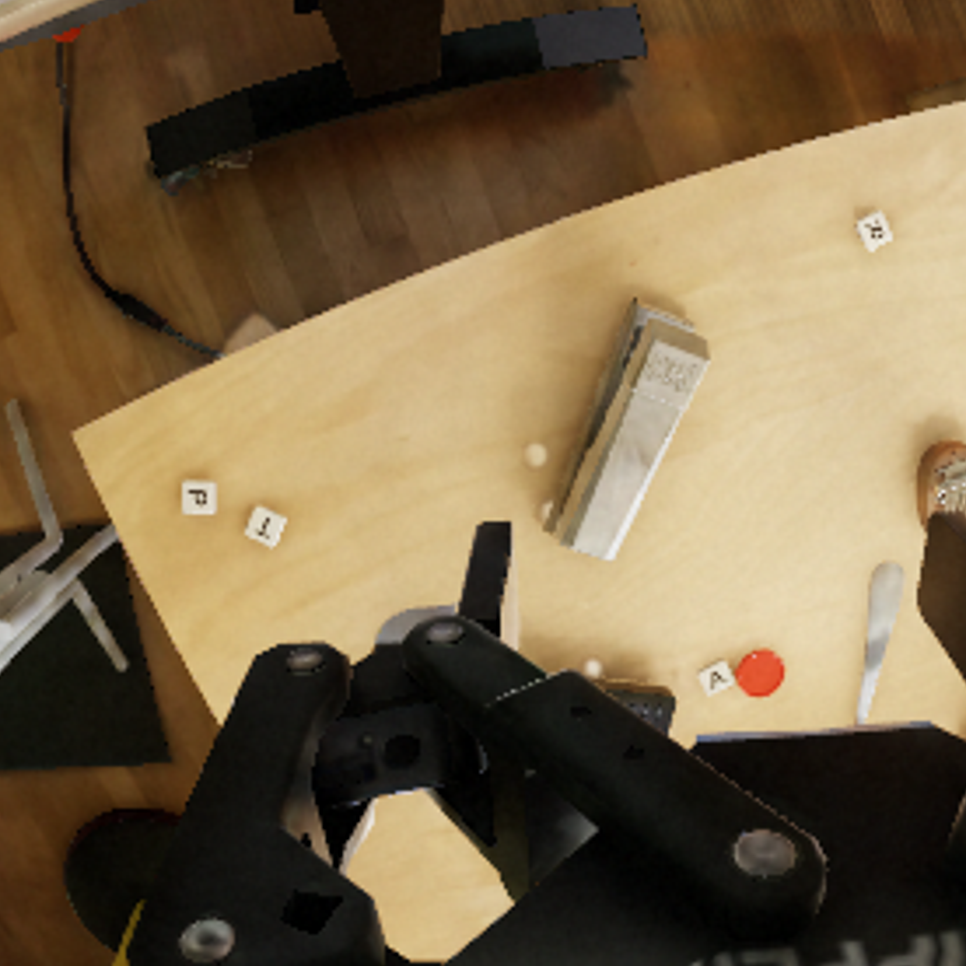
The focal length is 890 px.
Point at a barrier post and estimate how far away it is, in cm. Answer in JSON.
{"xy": [127, 866], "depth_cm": 128.4}
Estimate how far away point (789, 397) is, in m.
0.50
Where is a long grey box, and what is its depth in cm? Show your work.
Position in the image: (617, 460)
Opposite edges: (581, 552), (676, 315)
Apparent size = √((676 - 581)² + (552 - 315)²) = 255 px
True size ≈ 13.7 cm
Depth = focal length × true size / apparent size = 890 × 13.7 / 255 = 47.8 cm
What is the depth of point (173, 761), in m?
1.29
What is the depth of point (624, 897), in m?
0.08
